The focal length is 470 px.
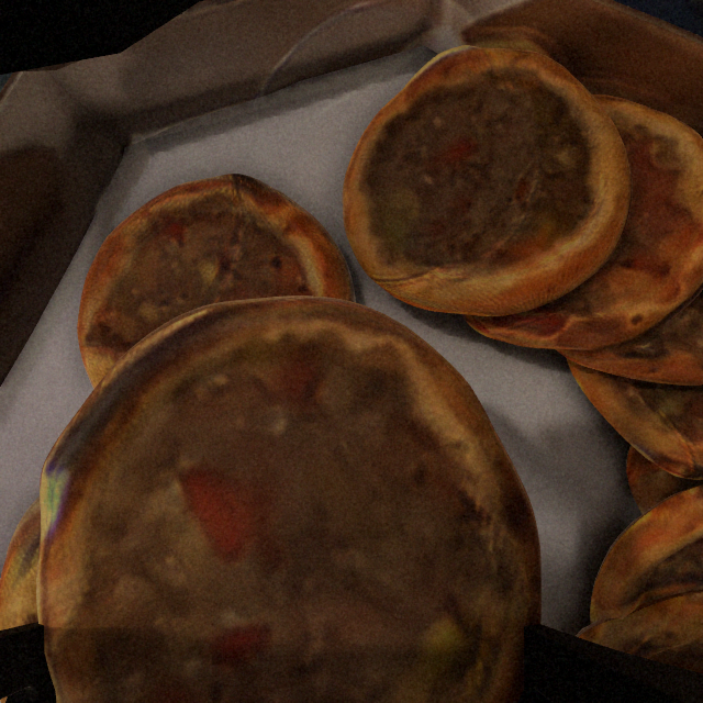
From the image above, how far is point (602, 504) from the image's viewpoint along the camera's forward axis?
180mm

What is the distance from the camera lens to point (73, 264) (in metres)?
0.188

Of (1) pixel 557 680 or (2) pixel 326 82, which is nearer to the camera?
(1) pixel 557 680

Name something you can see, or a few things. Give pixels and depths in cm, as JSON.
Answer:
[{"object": "baked pastry", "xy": [447, 209], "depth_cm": 16.9}]

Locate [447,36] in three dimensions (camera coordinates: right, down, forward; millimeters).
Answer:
(39, -129, 192)

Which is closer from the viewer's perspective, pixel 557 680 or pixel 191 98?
pixel 557 680

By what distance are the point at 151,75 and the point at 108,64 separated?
1.4 centimetres

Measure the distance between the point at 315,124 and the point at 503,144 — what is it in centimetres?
7.7

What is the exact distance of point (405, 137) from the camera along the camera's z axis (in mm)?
180

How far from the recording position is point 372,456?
9.8 cm

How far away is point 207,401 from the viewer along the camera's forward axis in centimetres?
10.0

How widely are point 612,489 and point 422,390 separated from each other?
0.417 feet

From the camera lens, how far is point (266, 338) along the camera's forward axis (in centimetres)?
10.0

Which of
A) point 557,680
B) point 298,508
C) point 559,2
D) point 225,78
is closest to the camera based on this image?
point 557,680

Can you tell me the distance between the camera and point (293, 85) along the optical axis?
0.652ft

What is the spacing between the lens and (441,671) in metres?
0.091

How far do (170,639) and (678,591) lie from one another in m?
0.159

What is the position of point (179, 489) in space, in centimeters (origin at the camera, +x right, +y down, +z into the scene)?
(-3.6, 2.9, 9.8)
